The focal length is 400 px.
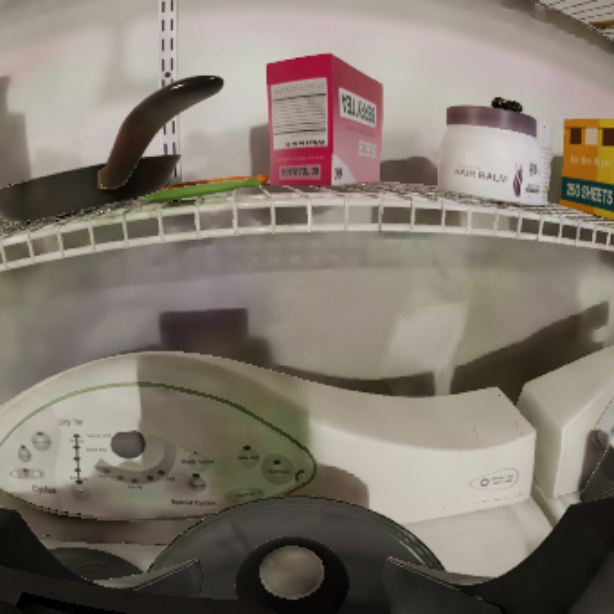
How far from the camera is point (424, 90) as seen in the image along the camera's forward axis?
56.1 cm

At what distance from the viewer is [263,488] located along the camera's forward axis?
34.5 cm

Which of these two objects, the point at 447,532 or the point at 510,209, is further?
the point at 447,532

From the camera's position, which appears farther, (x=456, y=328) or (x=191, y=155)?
(x=456, y=328)

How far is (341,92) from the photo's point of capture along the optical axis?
0.337 meters

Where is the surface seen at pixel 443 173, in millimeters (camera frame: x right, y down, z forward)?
(129, -130, 356)

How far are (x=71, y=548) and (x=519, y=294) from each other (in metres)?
0.819

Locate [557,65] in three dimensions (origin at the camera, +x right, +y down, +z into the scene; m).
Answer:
(0.462, -0.474, 0.566)

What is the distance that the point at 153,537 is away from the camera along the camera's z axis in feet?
1.078

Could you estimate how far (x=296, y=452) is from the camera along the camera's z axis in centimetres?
35.3

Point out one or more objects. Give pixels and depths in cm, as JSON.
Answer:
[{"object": "white jar", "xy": [508, 153], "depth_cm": 30.6}, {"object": "red box", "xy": [319, 101], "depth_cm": 33.0}, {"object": "black frying pan", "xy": [175, 96], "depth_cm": 16.2}, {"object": "orange box", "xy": [595, 182], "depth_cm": 41.0}]

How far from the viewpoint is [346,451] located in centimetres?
35.8

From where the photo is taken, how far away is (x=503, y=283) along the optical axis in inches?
27.57

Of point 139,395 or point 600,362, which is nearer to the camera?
point 139,395

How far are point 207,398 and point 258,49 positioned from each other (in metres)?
0.487

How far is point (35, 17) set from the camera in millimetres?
405

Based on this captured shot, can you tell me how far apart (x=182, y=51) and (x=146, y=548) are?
2.071ft

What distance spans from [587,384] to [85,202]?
1.890ft
